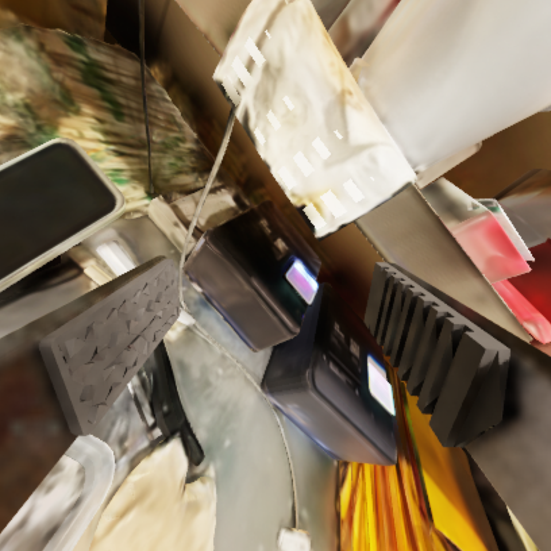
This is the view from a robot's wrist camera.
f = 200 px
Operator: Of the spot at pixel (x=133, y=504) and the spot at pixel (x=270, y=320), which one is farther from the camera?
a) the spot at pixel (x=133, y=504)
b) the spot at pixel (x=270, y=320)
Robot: b
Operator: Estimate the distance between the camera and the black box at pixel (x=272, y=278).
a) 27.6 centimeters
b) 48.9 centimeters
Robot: a
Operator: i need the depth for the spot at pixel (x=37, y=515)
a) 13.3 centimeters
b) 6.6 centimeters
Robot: a
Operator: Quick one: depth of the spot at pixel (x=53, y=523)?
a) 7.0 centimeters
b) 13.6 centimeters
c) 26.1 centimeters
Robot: b
